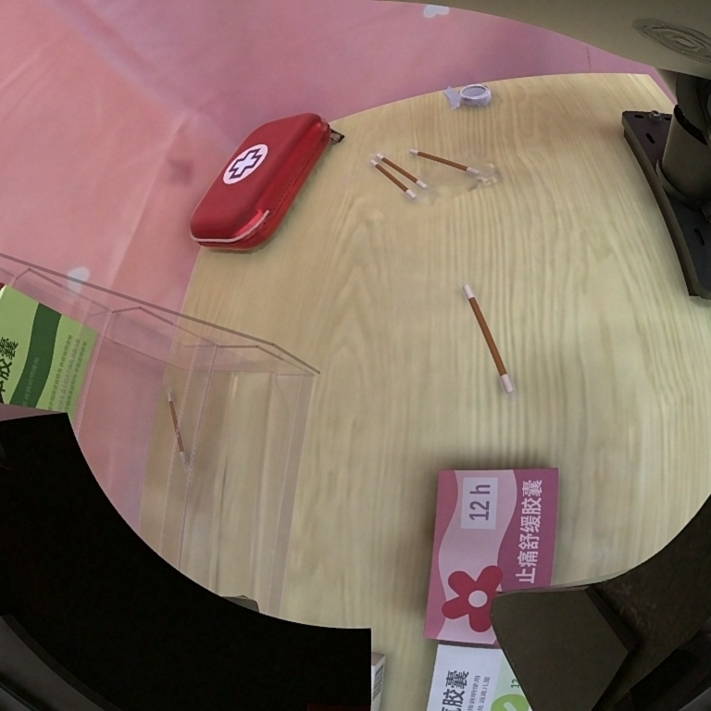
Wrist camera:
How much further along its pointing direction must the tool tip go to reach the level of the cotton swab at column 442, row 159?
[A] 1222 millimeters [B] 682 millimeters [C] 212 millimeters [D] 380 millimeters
C
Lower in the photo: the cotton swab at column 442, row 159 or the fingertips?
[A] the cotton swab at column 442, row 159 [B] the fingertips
B
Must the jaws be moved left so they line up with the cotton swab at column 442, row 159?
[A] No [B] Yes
A
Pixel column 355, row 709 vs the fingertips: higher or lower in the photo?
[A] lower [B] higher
A
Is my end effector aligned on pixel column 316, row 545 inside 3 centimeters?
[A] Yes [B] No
B
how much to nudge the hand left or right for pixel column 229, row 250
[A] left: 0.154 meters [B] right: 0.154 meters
A
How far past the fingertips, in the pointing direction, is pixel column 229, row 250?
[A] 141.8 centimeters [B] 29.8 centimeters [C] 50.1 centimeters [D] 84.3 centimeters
B
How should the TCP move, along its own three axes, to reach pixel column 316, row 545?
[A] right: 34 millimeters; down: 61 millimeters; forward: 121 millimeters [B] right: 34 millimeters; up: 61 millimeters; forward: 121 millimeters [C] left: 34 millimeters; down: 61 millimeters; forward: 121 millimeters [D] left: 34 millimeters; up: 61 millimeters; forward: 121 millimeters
C
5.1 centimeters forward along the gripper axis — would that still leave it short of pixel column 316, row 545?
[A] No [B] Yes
B
